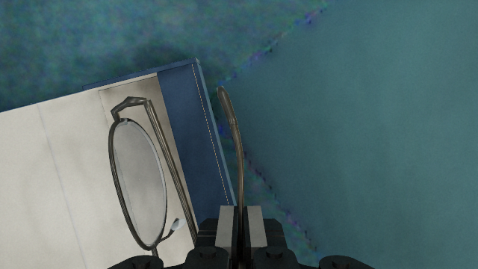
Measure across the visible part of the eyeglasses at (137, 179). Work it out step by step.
Physical size: about 2.4 cm
Endpoints: (115, 187), (176, 166)
Apparent size = sqrt((176 - 115)^2 + (187 - 166)^2) = 65 px
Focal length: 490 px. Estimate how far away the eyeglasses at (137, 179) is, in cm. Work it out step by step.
Depth = focal length * physical size / apparent size = 490 * 2.4 / 65 = 18.1 cm
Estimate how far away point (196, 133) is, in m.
0.207
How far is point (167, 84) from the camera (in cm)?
20.5
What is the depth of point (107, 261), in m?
0.240
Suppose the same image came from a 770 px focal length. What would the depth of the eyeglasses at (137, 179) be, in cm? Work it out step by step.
Depth = focal length * physical size / apparent size = 770 * 2.4 / 65 = 28.4 cm
